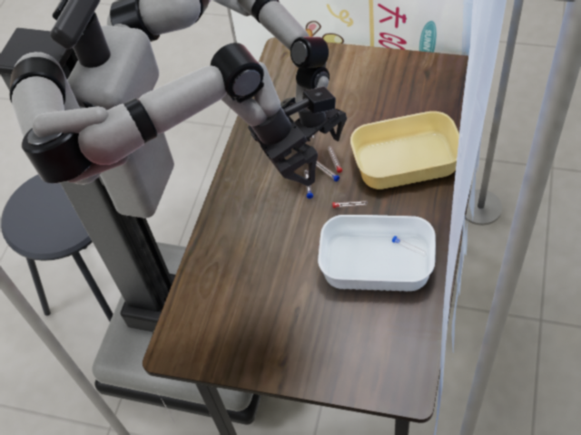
<question>How much is the distance from the stool at pixel [57, 227] to the yellow storage box at pixel [416, 157]?
(A) 2.17 m
(B) 1.02 m</question>
<answer>B</answer>
<question>Could you estimate how far the white storage box at pixel [367, 242] is from the camera?
(A) 0.77 m
(B) 1.74 m
(C) 1.16 m</question>
<answer>B</answer>
<question>i need the depth for the yellow storage box at pixel [416, 157]
(A) 1.21 m
(B) 1.86 m</question>
<answer>B</answer>
<question>depth of the stool at pixel [57, 227]
(A) 1.49 m
(B) 1.01 m
(C) 3.23 m
(D) 2.19 m</question>
<answer>D</answer>
<question>How much more depth does the spot at pixel [205, 24] have than the spot at pixel [378, 425]?
(A) 1.04 m
(B) 0.22 m
(C) 2.27 m
(D) 0.48 m</question>
<answer>A</answer>
<question>In this picture, how far from the camera is the spot at pixel [215, 359]?
(A) 1.62 m
(B) 0.89 m
(C) 0.49 m</question>
<answer>A</answer>
<question>From the camera, how far is the spot at pixel [275, 404]?
(A) 1.36 m
(B) 2.33 m
(C) 0.47 m
(D) 0.80 m</question>
<answer>B</answer>
<question>quick check: the spot at pixel [515, 17] or the spot at pixel [296, 431] closer to cam?
(A) the spot at pixel [515, 17]
(B) the spot at pixel [296, 431]</question>
<answer>A</answer>
